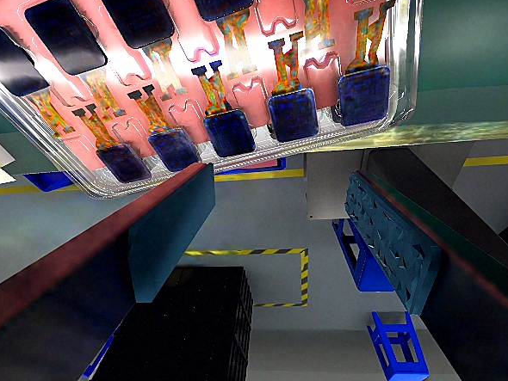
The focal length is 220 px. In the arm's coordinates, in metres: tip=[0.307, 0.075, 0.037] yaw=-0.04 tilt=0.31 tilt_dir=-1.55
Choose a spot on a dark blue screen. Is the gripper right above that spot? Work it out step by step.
Dark blue screen: at (28, 80)
Spot straight below the gripper: (279, 118)
Error right in the image ≈ -0.179 m
Error up in the image ≈ 0.022 m
Image right, in the arm's axes = (cos(yaw), sin(yaw)) = (cos(-0.04), sin(-0.04)) = (0.999, -0.040)
Image up, in the arm's axes = (-sin(yaw), cos(yaw)) = (0.040, 0.999)
Move = error right × image right + error up × image up = -0.179 × (0.999, -0.040) + 0.022 × (0.040, 0.999) = (-0.178, 0.029) m
New position = tip + move = (0.307, 0.075) + (-0.178, 0.029) = (0.129, 0.104) m
Distance to move = √((-0.178)² + 0.029²) = 0.180 m
Lined up (within 0.02 m)? 0.180 ≥ 0.02, so no
